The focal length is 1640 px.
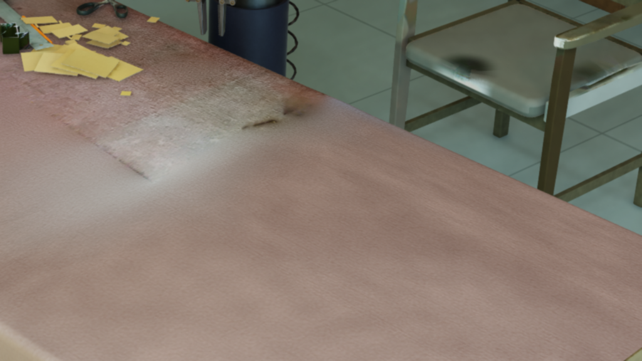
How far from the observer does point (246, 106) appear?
302.1cm

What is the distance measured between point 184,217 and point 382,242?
12.86 inches

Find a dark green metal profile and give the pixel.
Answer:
(9, 32)

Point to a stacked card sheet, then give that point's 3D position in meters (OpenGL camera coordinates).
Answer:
[41,66], at (-0.530, 0.216, -3.104)

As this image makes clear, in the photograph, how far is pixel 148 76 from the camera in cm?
311.2

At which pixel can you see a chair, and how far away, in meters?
[501,71], 4.133 meters

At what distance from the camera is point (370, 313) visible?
2.444 meters

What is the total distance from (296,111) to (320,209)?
1.169 feet

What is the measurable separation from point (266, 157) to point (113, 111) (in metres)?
0.319

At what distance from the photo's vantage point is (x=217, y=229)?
103.77 inches

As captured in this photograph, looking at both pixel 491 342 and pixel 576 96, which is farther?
pixel 576 96

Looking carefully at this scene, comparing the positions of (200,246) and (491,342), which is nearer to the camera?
(491,342)

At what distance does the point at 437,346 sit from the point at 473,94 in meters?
1.885

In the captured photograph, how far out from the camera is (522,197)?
9.107ft

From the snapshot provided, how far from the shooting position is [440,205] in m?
2.738

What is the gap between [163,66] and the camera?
3.156m

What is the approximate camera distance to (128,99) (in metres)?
3.025

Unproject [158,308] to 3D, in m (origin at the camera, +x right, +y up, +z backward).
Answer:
(-0.241, -0.189, -2.430)

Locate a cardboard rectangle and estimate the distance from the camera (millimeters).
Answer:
[28, 20], 3291 millimeters

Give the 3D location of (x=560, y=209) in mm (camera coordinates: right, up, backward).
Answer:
(402, -48, -2747)

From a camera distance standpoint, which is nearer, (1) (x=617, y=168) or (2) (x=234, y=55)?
(2) (x=234, y=55)
